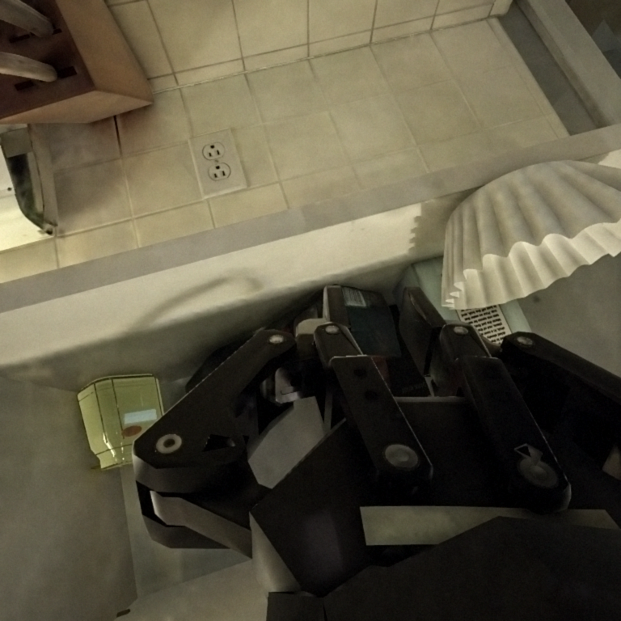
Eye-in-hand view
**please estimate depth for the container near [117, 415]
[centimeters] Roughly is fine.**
38 centimeters.

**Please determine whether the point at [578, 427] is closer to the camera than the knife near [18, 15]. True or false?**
True.

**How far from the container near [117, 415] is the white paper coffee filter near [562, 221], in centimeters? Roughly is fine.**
39 centimeters.

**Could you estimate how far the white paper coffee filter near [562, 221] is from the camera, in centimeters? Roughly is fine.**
21 centimeters.

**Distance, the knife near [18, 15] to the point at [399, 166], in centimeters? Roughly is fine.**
47 centimeters.

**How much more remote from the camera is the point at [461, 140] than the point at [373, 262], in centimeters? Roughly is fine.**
29 centimeters.

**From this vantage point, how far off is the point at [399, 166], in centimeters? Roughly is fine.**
60 centimeters.

